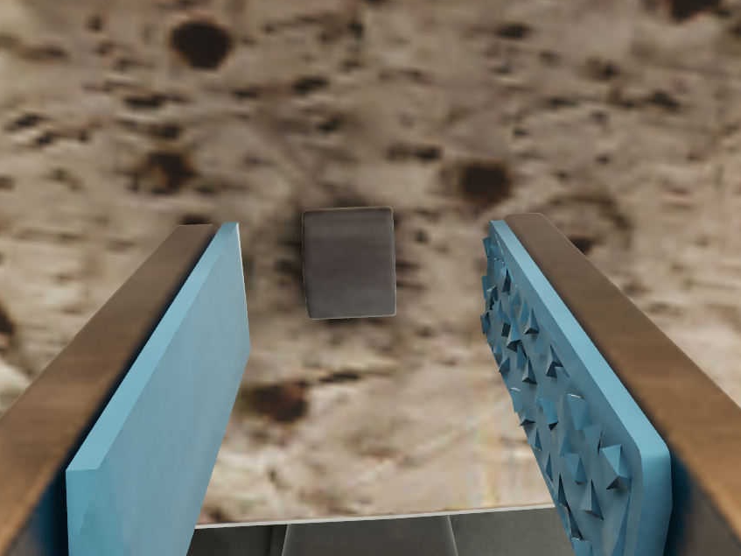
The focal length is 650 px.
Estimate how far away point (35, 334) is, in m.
0.124
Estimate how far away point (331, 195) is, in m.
0.122
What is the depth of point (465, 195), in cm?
12.2
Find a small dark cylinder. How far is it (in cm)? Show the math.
Pixel: (345, 272)
Endpoints: (346, 207), (351, 317)
Apparent size = √((351 - 346)² + (317 - 207)²) = 110 px
True size ≈ 2.0 cm
Depth = focal length × true size / apparent size = 650 × 2.0 / 110 = 11.8 cm
